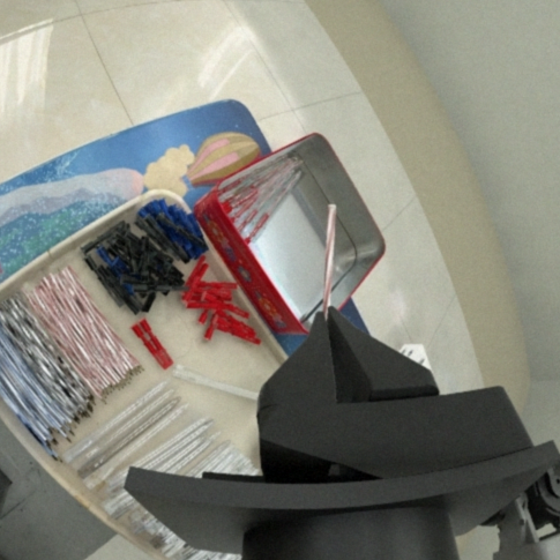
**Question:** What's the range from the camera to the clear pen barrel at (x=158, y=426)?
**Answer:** approximately 28.1 cm

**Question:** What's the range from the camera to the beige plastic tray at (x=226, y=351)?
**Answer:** approximately 34.4 cm

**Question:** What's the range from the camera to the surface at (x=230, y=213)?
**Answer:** approximately 36.5 cm

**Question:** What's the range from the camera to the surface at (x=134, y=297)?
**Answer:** approximately 28.9 cm

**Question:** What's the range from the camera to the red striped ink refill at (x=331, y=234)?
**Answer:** approximately 13.0 cm

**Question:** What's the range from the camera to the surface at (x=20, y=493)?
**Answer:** approximately 33.1 cm

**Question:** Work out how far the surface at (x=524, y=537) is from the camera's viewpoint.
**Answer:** approximately 15.0 cm

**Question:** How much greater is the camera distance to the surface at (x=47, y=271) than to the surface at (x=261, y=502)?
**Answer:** approximately 19.2 cm

